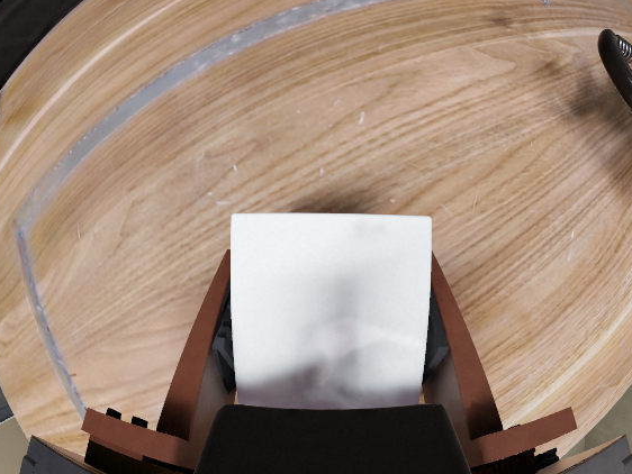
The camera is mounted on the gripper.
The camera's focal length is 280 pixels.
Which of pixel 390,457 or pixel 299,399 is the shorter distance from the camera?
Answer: pixel 390,457
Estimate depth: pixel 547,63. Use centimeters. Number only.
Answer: 16.1
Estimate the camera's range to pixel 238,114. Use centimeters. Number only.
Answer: 16.7
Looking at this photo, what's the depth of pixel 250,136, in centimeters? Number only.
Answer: 16.6
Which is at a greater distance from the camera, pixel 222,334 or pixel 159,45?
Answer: pixel 159,45
